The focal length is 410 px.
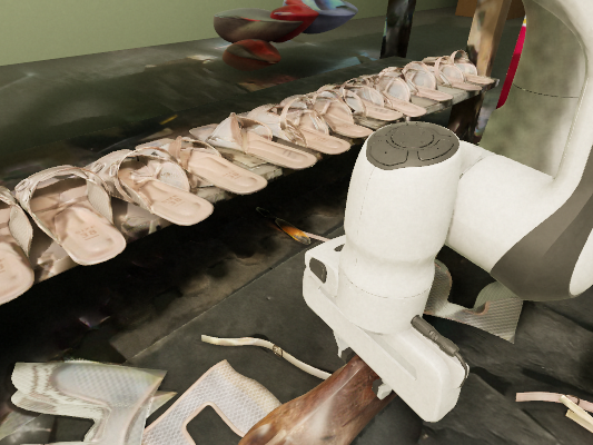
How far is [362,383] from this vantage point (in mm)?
456

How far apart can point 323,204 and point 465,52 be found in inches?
26.04

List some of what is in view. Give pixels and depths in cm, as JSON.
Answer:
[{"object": "finished pink sandal", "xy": [230, 134], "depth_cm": 71.0}]

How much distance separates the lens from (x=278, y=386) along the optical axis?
0.59 meters

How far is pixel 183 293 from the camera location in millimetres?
736

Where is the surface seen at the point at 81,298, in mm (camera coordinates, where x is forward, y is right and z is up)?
(714, -381, -135)

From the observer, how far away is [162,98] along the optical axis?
1.64 meters

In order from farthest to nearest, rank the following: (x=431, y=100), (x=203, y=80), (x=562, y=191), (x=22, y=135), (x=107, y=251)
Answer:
(x=203, y=80)
(x=22, y=135)
(x=431, y=100)
(x=107, y=251)
(x=562, y=191)

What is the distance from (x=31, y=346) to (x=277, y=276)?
16.41 inches

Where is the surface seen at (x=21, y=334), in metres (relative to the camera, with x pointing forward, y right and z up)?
(0.644, -0.441, -0.179)

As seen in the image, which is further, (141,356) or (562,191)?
(141,356)

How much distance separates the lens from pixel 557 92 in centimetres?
62.8

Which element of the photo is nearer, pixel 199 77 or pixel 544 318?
pixel 544 318

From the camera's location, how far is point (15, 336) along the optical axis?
2.100 feet

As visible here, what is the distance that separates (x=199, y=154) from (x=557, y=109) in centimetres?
57.5

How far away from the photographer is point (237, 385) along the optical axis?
22.92 inches

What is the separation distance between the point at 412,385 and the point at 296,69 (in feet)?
6.38

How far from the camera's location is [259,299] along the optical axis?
0.73 metres
